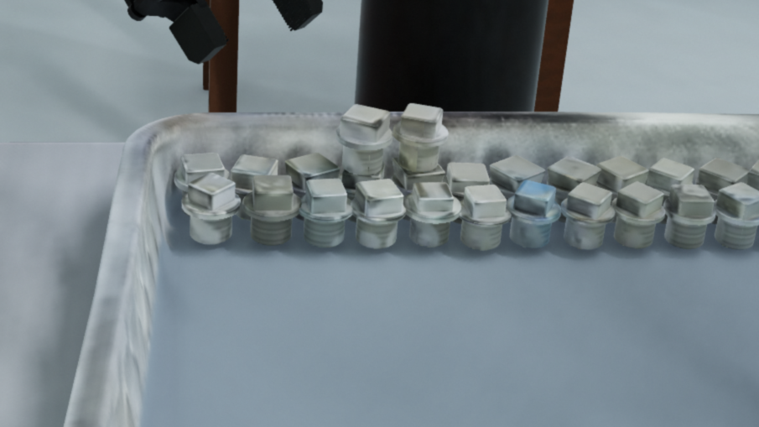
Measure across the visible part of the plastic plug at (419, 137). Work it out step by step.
Actual span ≈ 3.3 cm
Edges: (414, 171), (424, 105)
Apparent span = √((424 − 414)² + (171 − 105)²) = 67 px
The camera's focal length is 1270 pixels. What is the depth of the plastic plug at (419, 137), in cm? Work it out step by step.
Distance from the camera = focal length × actual span / apparent span = 1270 × 3.3 / 67 = 62.6 cm
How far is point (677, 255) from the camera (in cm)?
62.1
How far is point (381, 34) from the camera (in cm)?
84.9
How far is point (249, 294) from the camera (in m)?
0.559
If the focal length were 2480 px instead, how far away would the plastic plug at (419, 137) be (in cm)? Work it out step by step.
Distance from the camera = focal length × actual span / apparent span = 2480 × 3.3 / 67 = 122.1 cm
